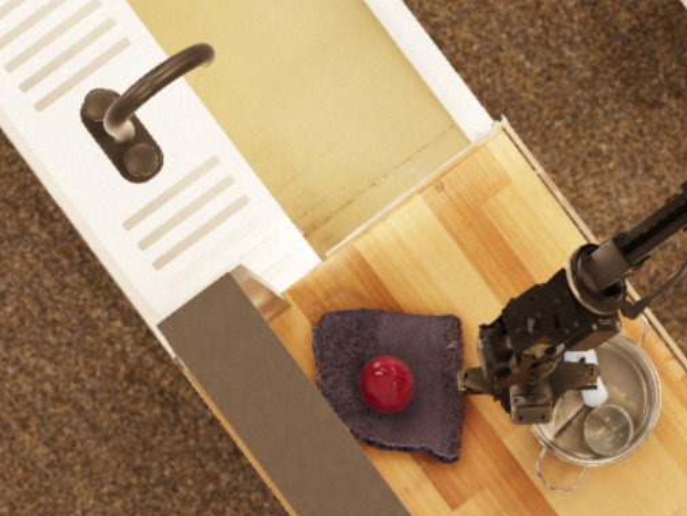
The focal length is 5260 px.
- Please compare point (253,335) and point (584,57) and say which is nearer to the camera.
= point (253,335)
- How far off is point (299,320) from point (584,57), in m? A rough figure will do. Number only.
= 0.6
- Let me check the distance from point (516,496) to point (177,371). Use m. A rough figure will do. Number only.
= 0.6
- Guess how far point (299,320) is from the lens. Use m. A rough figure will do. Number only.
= 3.8
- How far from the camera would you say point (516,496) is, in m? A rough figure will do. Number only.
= 3.8
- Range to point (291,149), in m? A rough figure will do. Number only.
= 3.9
